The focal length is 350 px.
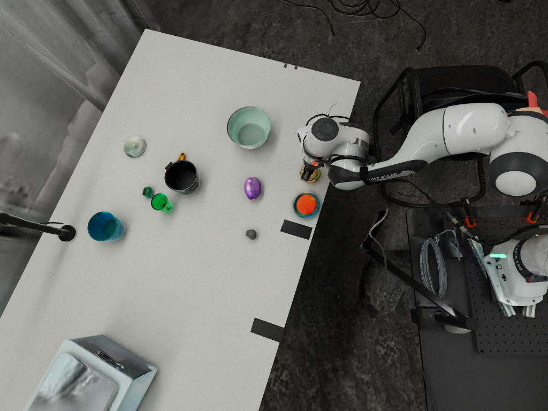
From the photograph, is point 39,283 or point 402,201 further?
point 402,201

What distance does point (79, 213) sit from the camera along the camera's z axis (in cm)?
132.8

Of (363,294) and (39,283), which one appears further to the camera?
(363,294)

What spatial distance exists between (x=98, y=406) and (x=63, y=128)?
3.533 ft

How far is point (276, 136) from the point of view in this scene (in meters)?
1.337

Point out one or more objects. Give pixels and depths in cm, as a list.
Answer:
- purple toy (253, 188): 123.1 cm
- blue saucer (309, 193): 125.8 cm
- pale green lid (136, 150): 136.1 cm
- green cup (159, 205): 128.6 cm
- green bowl (247, 132): 134.9 cm
- black pot (184, 178): 132.4 cm

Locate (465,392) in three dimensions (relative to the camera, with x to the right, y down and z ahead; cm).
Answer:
(62.3, 60.6, 112.6)

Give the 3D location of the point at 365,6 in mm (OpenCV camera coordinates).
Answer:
(616, -1343, 2343)

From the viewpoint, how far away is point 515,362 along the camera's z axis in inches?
44.69

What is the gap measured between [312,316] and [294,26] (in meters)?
1.897

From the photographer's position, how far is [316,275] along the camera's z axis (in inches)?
77.61

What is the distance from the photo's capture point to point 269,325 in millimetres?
1176

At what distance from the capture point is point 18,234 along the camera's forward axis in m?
1.350

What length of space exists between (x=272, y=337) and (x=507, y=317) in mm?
781

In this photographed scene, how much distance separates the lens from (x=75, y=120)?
4.869ft

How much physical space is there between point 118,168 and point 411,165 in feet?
3.551

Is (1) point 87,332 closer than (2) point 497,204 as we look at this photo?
Yes

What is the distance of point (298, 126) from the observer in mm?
1340
